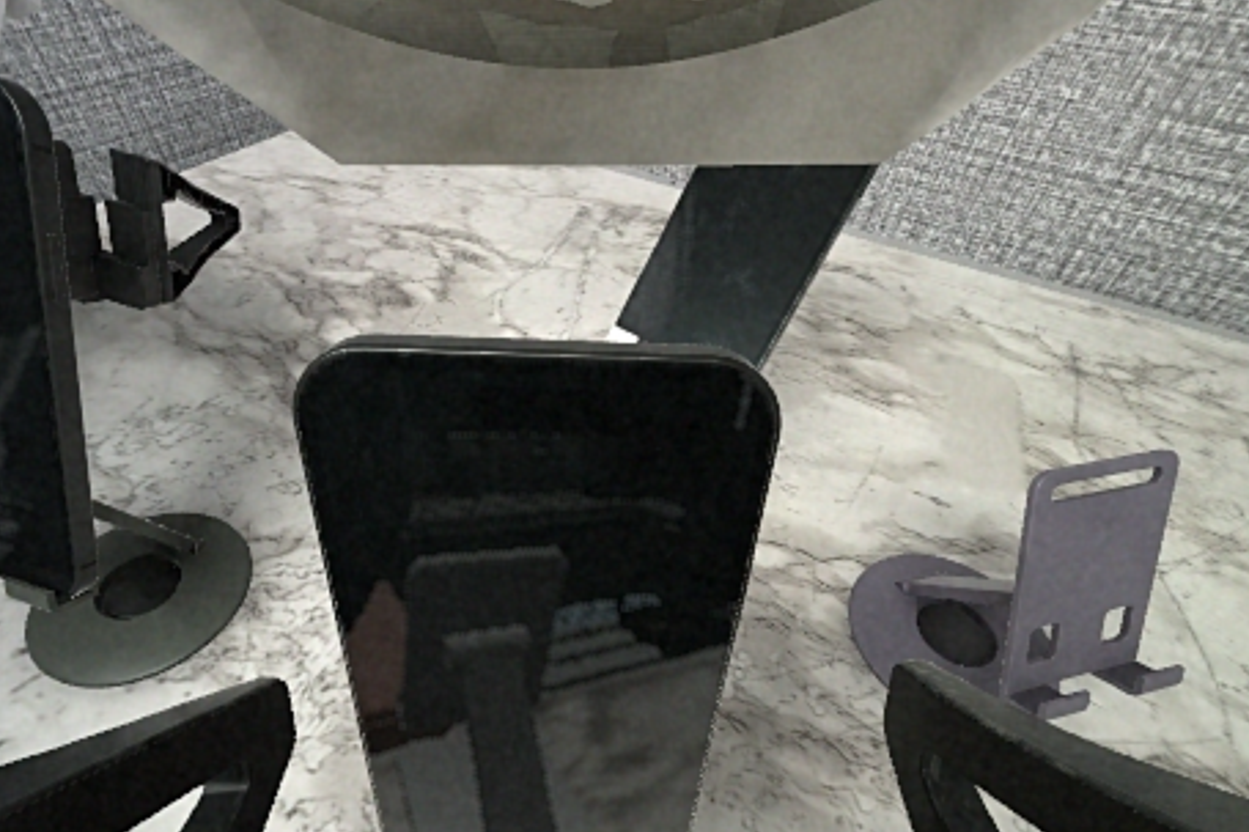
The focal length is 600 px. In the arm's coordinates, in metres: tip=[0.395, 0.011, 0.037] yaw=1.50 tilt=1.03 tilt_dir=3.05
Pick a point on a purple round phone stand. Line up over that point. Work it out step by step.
Purple round phone stand: pixel (1085, 550)
Going straight down, the gripper lands at: (578, 762)
Gap right in the picture ≈ 0.163 m
Gap up in the picture ≈ 0.072 m
Picture right, in the arm's axes = (cos(yaw), sin(yaw)) = (cos(1.50), sin(1.50)) = (0.071, 0.997)
Picture up, in the arm's axes = (-sin(yaw), cos(yaw)) = (-0.997, 0.071)
Move = gap right · picture right + gap up · picture up = 0.163 · (0.071, 0.997) + 0.072 · (-0.997, 0.071) = (-0.060, 0.168) m
Goal = tip + move = (0.395, 0.011) + (-0.060, 0.168) = (0.335, 0.179) m
Distance to move = √((-0.060)² + 0.168²) = 0.178 m
Already lined up (within 0.02 m)? 0.178 ≥ 0.02, so no
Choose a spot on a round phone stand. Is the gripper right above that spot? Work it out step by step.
Round phone stand: pixel (149, 621)
Going straight down, the gripper lands at: (578, 762)
Gap right in the picture ≈ -0.169 m
Gap up in the picture ≈ 0.079 m
Picture right, in the arm's axes = (cos(yaw), sin(yaw)) = (cos(1.50), sin(1.50)) = (0.071, 0.997)
Picture up, in the arm's axes = (-sin(yaw), cos(yaw)) = (-0.997, 0.071)
Move = gap right · picture right + gap up · picture up = -0.169 · (0.071, 0.997) + 0.079 · (-0.997, 0.071) = (-0.091, -0.163) m
Goal = tip + move = (0.395, 0.011) + (-0.091, -0.163) = (0.304, -0.152) m
Distance to move = √((-0.091)² + (-0.163)²) = 0.187 m
Lined up (within 0.02 m)? 0.187 ≥ 0.02, so no
